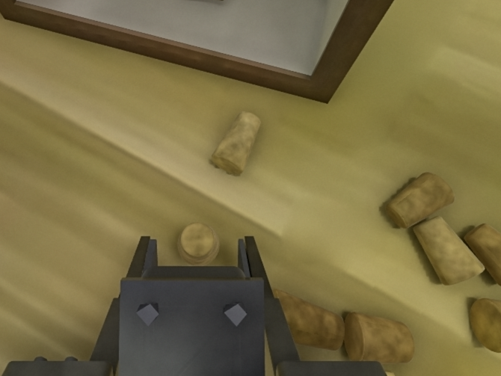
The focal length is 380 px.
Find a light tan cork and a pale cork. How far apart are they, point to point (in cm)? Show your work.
Light tan cork: pixel (200, 236), depth ≈ 17.2 cm
Pale cork: pixel (446, 261), depth ≈ 18.8 cm
Gap in the image plane ≈ 12.3 cm
Depth gap = 18.8 − 17.2 = 1.6 cm
Total distance = √(gap in the image plane² + depth gap²) = √(12.3² + 1.6²) = 12.4 cm
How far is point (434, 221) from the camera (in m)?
0.20
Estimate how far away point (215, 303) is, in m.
0.07
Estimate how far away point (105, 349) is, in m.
0.11
